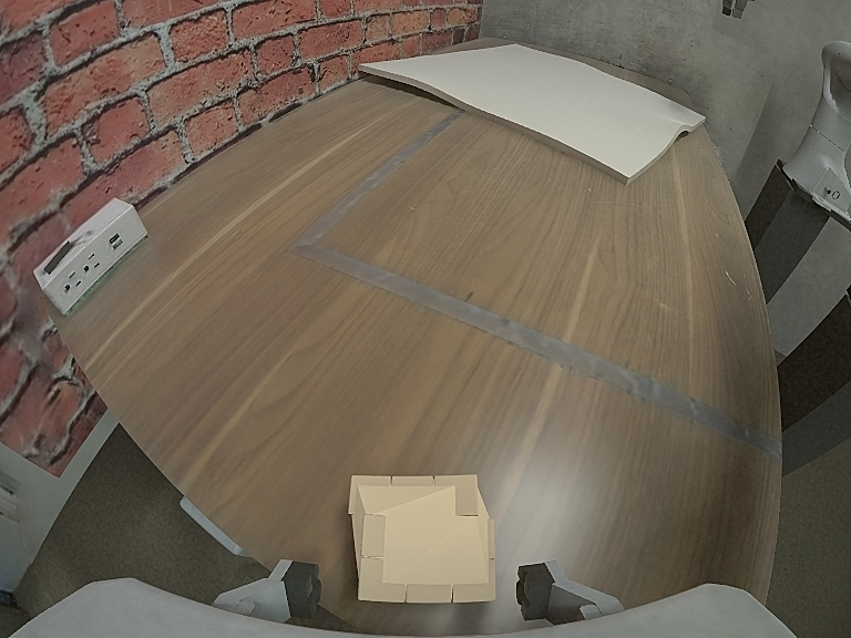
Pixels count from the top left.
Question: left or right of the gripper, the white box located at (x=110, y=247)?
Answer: left

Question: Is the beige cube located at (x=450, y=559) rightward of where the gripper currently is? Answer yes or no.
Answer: yes

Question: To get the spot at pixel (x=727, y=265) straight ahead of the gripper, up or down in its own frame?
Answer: up

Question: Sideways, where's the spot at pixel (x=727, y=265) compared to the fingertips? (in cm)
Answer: right: 34.6 centimeters

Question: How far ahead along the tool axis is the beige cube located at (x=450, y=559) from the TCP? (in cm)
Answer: 0.5 centimeters

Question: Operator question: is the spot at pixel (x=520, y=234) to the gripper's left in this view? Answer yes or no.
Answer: no

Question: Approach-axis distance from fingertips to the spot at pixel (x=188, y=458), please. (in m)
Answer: 0.081 meters

